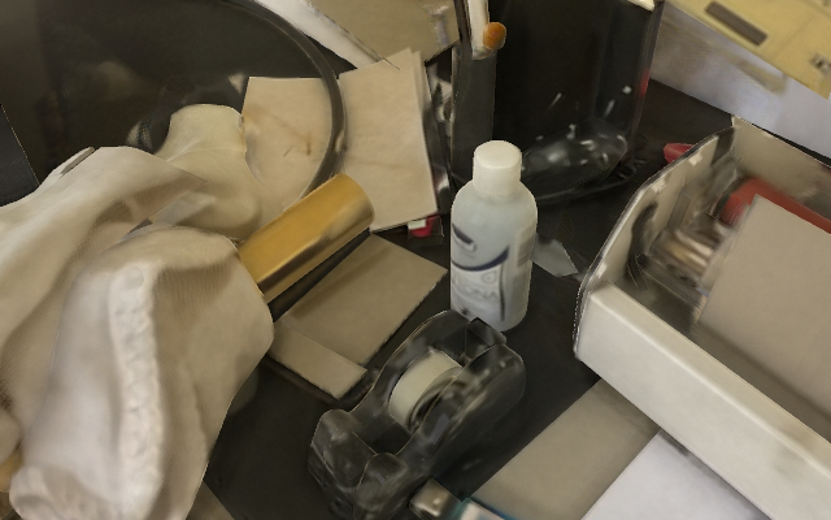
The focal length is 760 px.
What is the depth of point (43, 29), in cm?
65.3
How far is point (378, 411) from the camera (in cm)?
34.5
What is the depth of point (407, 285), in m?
0.427
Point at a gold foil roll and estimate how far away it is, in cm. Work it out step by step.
Pixel: (272, 254)
Edge pixels: (286, 209), (324, 259)
Apparent size = √((324 − 286)² + (259 − 209)²) = 63 px
True size ≈ 3.3 cm
Depth = focal length × true size ÷ apparent size = 760 × 3.3 ÷ 63 = 39.8 cm
